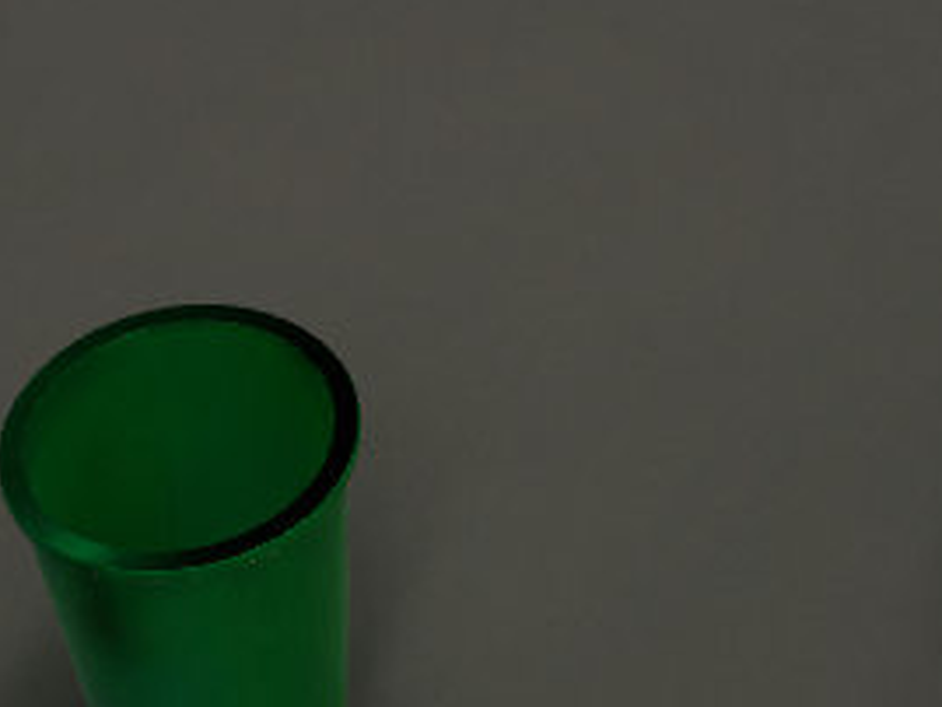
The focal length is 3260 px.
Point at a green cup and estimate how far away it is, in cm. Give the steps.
Pixel: (190, 694)
Edge pixels: (39, 561), (346, 561)
Size in pixels = 346 - 39 = 307 px
Physical size: about 5.3 cm
Distance from the camera = focal length * physical size / size in pixels = 3260 * 5.3 / 307 = 56.3 cm
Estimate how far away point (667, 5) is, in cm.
74.8
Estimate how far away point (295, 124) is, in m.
0.726
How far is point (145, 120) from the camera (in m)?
0.731
